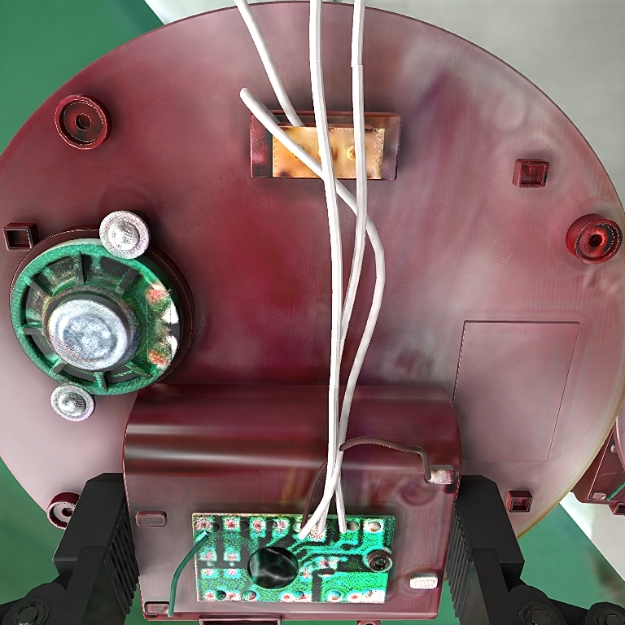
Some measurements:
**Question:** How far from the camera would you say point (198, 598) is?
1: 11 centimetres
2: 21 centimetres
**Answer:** 1: 11 centimetres

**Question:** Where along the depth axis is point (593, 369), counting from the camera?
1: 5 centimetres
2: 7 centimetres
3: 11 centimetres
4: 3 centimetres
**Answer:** 3: 11 centimetres

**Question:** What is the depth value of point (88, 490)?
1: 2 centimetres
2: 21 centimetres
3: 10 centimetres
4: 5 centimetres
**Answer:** 3: 10 centimetres

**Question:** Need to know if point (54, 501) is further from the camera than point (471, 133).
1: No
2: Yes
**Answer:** 2: Yes

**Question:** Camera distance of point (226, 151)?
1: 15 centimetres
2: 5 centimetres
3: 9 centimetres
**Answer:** 3: 9 centimetres

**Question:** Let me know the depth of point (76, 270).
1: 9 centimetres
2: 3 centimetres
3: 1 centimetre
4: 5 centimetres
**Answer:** 1: 9 centimetres

